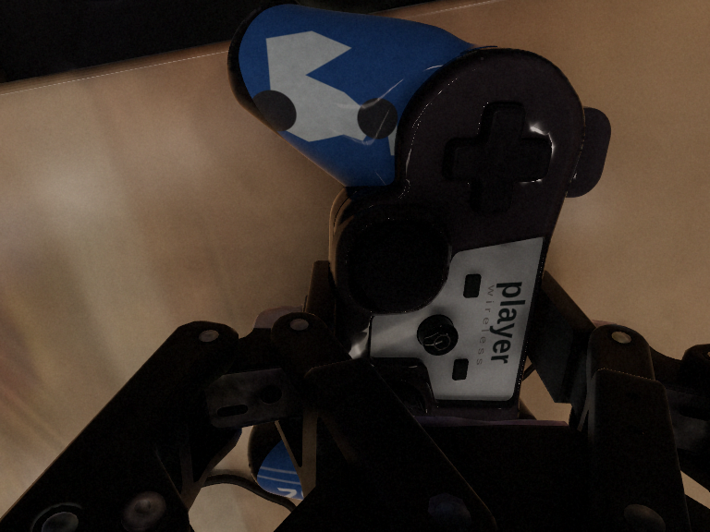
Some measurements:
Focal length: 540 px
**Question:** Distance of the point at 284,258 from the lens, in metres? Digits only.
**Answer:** 0.204

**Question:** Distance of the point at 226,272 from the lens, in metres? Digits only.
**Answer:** 0.203

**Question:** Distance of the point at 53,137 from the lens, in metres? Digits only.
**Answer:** 0.175

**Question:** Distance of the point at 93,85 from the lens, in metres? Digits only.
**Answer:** 0.171

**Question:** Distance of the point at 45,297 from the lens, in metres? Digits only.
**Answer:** 0.196

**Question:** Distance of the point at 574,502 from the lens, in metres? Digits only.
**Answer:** 0.079

